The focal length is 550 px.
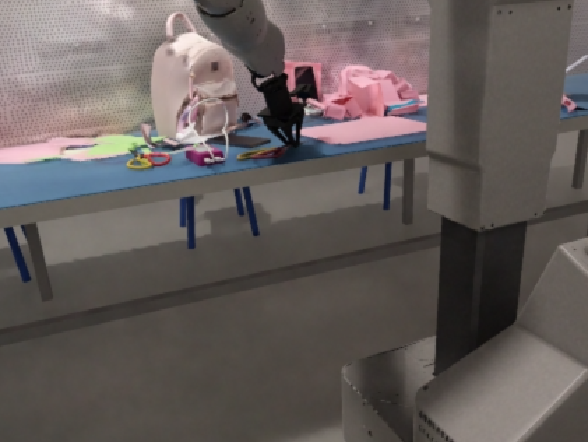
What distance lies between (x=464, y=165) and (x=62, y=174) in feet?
2.778

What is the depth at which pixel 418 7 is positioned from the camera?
1917 millimetres

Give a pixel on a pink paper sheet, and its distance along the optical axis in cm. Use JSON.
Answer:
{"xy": [335, 134], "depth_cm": 140.7}

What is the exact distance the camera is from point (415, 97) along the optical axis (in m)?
1.827

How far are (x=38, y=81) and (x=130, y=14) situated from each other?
321mm

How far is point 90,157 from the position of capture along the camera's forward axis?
134.1 centimetres

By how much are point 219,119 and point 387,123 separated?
0.451 meters

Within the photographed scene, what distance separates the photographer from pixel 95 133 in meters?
1.600

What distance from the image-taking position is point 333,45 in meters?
1.830

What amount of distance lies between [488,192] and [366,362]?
544mm

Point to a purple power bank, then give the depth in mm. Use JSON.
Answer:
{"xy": [193, 153], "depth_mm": 1216}

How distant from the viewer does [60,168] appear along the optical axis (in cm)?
126.2

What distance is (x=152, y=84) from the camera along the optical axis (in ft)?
4.912

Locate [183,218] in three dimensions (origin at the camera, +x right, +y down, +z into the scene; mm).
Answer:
(-602, -12, 2981)

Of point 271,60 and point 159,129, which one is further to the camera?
point 159,129

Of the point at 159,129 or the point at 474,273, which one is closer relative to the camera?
the point at 474,273

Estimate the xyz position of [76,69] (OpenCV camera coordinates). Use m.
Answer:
(-0.616, -0.428, 1.540)

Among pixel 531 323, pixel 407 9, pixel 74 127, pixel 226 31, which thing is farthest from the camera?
pixel 407 9

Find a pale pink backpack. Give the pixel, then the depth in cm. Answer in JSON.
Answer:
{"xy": [210, 72], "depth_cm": 147.4}

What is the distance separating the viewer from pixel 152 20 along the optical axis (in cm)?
159.2
